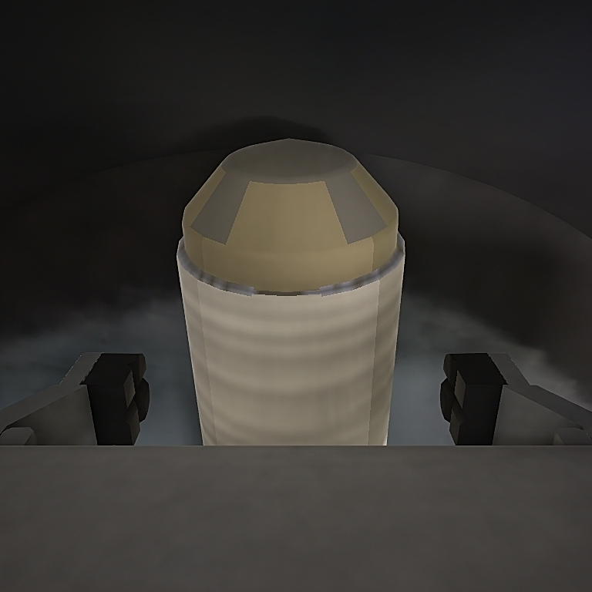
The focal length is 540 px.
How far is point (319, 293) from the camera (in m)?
0.099
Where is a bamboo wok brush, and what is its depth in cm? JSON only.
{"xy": [270, 283], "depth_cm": 9.9}
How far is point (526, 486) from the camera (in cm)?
7.9
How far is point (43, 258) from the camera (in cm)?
14.3
